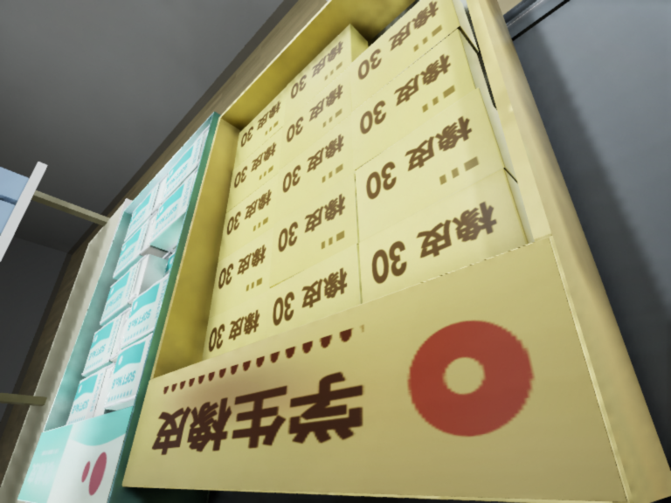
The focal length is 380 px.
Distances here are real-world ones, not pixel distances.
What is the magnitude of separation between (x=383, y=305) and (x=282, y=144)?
0.10m

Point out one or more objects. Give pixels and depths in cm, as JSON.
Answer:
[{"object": "yellow tray", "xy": [543, 368], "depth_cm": 4.4}, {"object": "packed yellow eraser", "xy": [411, 167], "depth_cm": 9.3}]

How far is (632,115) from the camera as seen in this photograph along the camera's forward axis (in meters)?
0.07

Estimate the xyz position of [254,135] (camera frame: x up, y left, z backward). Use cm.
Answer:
(5.3, 3.7, -17.4)

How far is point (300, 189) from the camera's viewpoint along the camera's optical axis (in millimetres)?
128

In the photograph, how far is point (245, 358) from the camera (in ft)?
0.29

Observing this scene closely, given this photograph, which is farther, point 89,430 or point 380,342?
point 89,430

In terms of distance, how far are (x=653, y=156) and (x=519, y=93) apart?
2.6 cm

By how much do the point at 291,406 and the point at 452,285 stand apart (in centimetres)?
3.8

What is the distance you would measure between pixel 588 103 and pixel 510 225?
0.116 ft

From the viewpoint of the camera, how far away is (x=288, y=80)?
167 mm

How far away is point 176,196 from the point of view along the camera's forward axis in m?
0.19

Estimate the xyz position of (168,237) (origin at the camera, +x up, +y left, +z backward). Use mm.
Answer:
(7, 83, -190)

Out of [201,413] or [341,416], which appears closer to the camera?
[341,416]

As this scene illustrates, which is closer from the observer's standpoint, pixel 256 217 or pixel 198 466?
pixel 198 466

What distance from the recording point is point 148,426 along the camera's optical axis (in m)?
0.11

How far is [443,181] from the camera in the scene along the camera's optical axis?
0.277 ft

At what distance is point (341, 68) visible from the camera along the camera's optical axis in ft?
0.45
